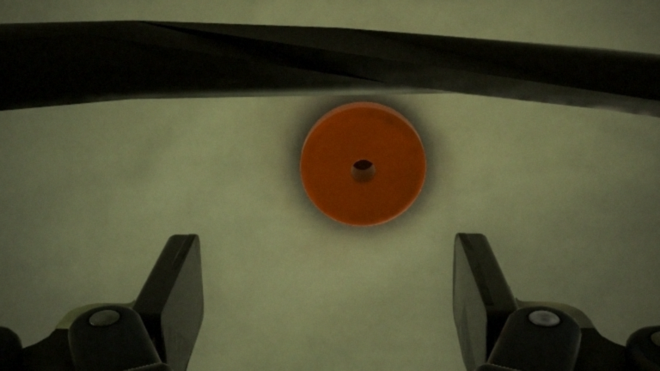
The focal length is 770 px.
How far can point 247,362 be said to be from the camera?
0.860 ft

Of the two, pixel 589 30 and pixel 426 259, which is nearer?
pixel 589 30

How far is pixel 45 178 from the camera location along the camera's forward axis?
23.9cm

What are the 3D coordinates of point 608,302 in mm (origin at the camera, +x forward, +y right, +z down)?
(252, 91, 38)

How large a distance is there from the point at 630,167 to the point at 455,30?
7.0cm

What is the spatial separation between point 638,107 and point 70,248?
22.0cm

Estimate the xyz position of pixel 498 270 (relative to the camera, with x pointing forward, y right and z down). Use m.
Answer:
(0.149, 0.033, 0.017)

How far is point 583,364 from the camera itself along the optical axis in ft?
0.405

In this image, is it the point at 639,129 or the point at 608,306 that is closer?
the point at 639,129

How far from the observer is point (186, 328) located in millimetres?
155

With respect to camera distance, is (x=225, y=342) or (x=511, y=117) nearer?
(x=511, y=117)

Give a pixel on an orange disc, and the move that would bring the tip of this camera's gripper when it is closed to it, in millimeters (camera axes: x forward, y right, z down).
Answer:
[369,190], offset (50, 12, -17)

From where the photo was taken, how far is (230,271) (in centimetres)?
25.0

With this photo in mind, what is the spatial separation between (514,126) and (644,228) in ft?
0.181

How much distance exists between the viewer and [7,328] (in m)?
0.124

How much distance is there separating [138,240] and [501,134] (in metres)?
0.119

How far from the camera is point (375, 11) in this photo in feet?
0.717

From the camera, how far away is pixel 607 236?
243mm
